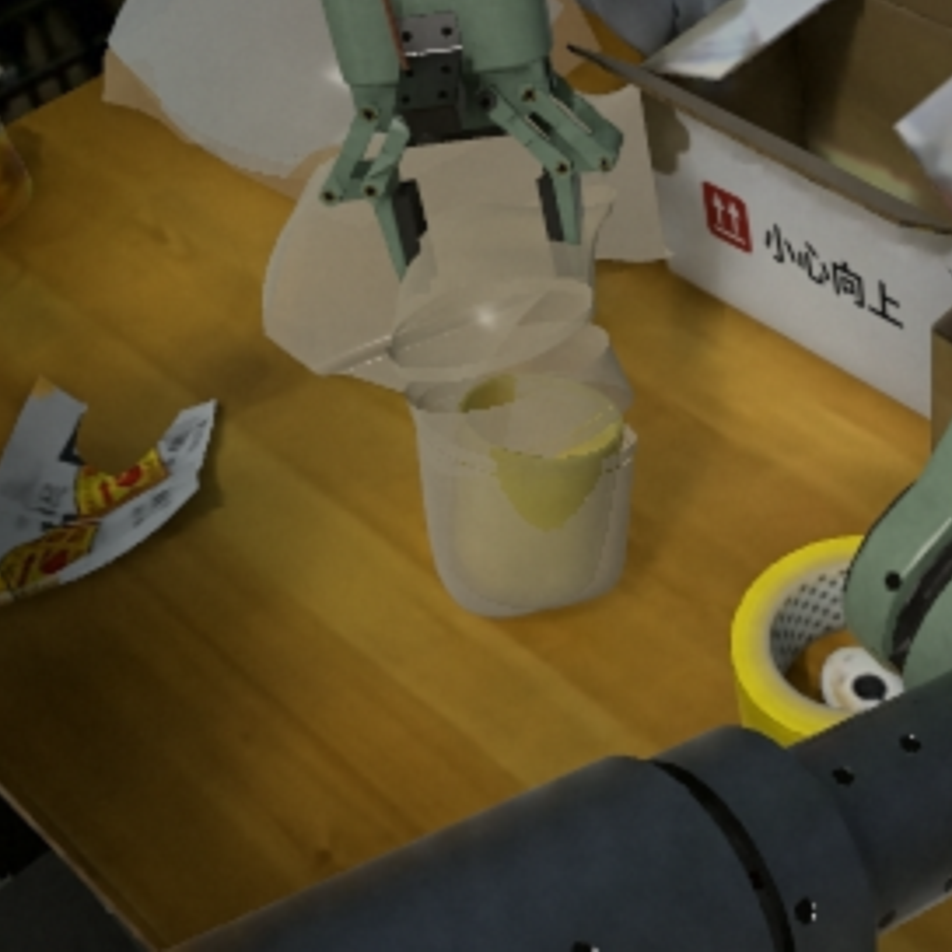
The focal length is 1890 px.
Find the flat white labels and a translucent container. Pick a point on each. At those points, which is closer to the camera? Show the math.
Flat white labels: pixel (50, 449), depth ≈ 104.2 cm
Translucent container: pixel (509, 299), depth ≈ 90.8 cm
Depths: 90.8 < 104.2
Closer: translucent container
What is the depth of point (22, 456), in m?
1.036
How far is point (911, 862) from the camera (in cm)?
40.6
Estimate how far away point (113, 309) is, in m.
1.128
